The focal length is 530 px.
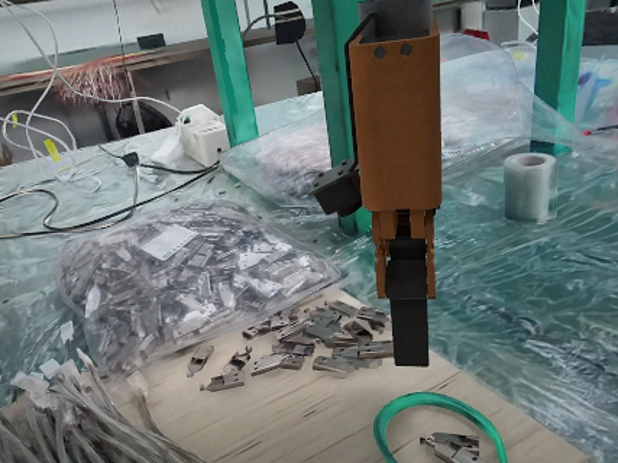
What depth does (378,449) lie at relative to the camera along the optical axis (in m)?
0.339

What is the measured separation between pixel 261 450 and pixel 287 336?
4.49 inches

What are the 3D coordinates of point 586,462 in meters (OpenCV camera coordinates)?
(0.162, 0.134, 0.314)

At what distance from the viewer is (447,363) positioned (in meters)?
0.403

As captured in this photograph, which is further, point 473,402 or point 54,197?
point 54,197

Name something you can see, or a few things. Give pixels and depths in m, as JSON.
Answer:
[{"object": "plug shell", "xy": [381, 353], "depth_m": 0.352}, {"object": "green ring", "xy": [385, 411], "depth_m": 0.356}]

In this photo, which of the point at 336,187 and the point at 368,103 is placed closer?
the point at 368,103

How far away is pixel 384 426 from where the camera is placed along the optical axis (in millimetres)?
345

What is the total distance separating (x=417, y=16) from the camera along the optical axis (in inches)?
9.83

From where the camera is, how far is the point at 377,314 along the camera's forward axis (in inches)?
17.85

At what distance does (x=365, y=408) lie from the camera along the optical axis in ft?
1.218

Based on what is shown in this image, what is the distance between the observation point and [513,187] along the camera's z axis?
1.946 ft

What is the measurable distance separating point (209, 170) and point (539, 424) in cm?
70.9

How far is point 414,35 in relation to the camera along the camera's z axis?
0.788 feet

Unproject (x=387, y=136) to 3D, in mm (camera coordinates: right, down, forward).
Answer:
(37, -44, 250)

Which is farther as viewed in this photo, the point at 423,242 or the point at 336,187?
the point at 423,242

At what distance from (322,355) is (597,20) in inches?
65.19

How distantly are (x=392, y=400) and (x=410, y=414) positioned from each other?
0.018 metres
